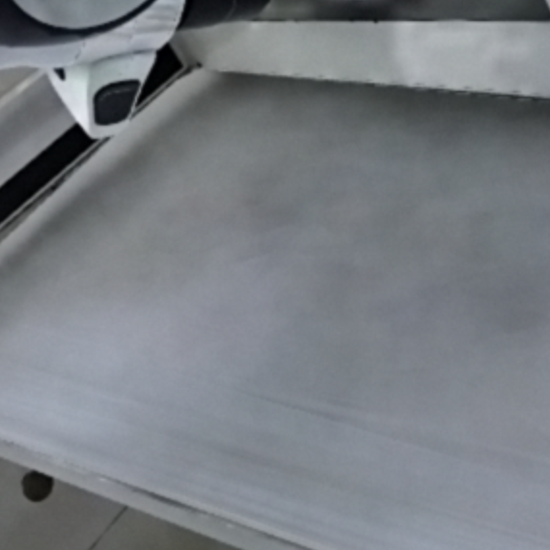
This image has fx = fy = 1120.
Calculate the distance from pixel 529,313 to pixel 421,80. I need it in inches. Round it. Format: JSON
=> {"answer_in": 7}
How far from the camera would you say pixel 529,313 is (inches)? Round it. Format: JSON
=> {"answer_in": 16}
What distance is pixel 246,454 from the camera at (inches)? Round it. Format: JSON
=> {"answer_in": 17}
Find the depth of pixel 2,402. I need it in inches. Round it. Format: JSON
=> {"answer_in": 22}
